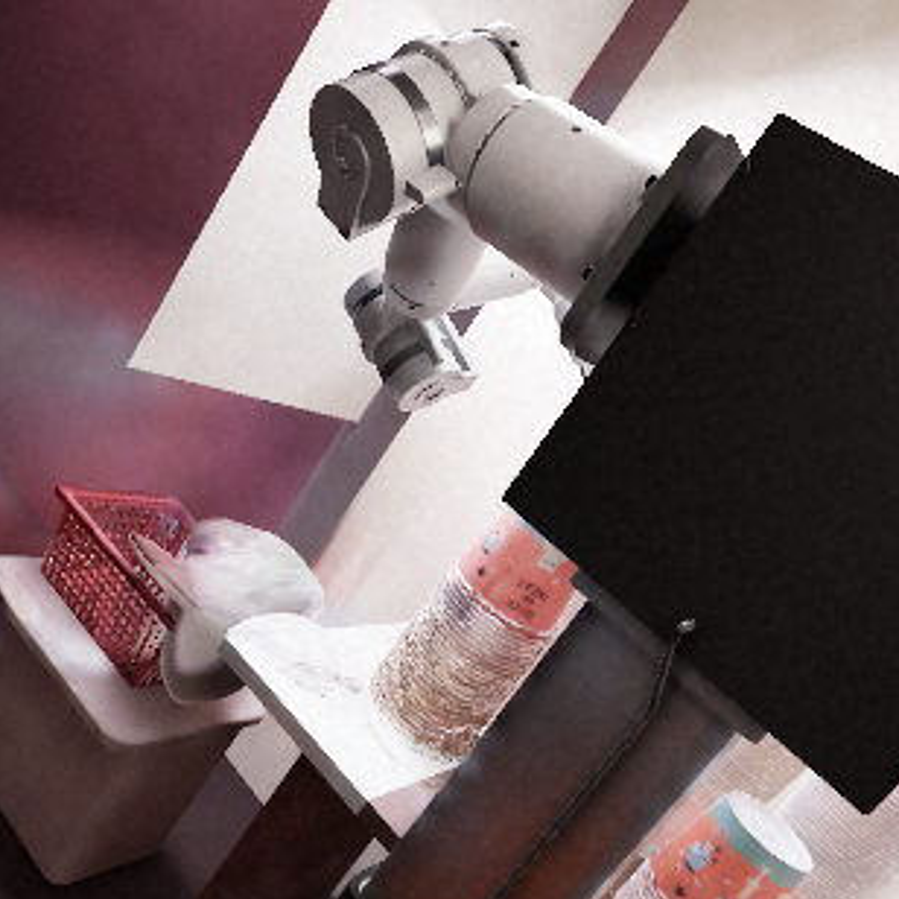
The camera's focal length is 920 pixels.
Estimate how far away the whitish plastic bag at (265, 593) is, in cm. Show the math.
Real span ≈ 21.2 cm
Endpoints: (172, 616), (317, 581)
Apparent span = √((317 − 172)² + (616 − 581)²) = 149 px
Depth = focal length × real span ÷ apparent span = 920 × 21.2 ÷ 149 = 130.9 cm
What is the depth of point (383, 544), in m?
1.823
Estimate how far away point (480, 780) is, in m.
0.629
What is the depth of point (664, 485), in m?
0.553
